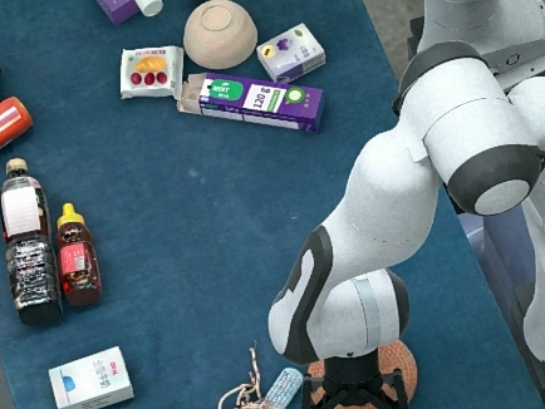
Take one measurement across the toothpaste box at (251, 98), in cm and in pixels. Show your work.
Actual span ≈ 6.5 cm
Endpoints: (248, 121), (254, 79)
Span in pixels = sqrt((254 - 248)^2 + (121 - 79)^2) = 42 px
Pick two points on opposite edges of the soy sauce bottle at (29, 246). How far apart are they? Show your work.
Actual span ≈ 6.4 cm
Endpoints: (7, 250), (51, 243)
Span in pixels = sqrt((51 - 7)^2 + (250 - 243)^2) = 45 px
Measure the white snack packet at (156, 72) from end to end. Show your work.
Actual span ≈ 9.5 cm
Endpoints: (120, 72), (181, 73)
Span in pixels = sqrt((181 - 120)^2 + (73 - 72)^2) = 61 px
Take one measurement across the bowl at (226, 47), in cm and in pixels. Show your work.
Actual span ≈ 11.3 cm
Endpoints: (184, 34), (257, 34)
Span in pixels = 257 - 184 = 73 px
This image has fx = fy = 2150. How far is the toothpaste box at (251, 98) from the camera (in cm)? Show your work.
Depth = focal length * actual span / span in pixels = 2150 * 6.5 / 42 = 332.7 cm
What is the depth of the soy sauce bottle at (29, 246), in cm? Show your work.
Depth = focal length * actual span / span in pixels = 2150 * 6.4 / 45 = 305.8 cm
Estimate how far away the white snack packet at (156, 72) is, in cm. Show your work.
Depth = focal length * actual span / span in pixels = 2150 * 9.5 / 61 = 334.8 cm
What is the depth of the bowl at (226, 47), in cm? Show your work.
Depth = focal length * actual span / span in pixels = 2150 * 11.3 / 73 = 332.8 cm
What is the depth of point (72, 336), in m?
3.131
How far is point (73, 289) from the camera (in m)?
3.111
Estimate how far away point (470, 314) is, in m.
3.093
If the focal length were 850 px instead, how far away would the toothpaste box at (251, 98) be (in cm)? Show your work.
Depth = focal length * actual span / span in pixels = 850 * 6.5 / 42 = 131.5 cm
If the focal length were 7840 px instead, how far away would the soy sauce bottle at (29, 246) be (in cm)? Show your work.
Depth = focal length * actual span / span in pixels = 7840 * 6.4 / 45 = 1115.0 cm
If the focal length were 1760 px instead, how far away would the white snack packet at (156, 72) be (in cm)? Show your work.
Depth = focal length * actual span / span in pixels = 1760 * 9.5 / 61 = 274.1 cm
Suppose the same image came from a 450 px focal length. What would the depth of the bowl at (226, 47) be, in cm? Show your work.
Depth = focal length * actual span / span in pixels = 450 * 11.3 / 73 = 69.7 cm
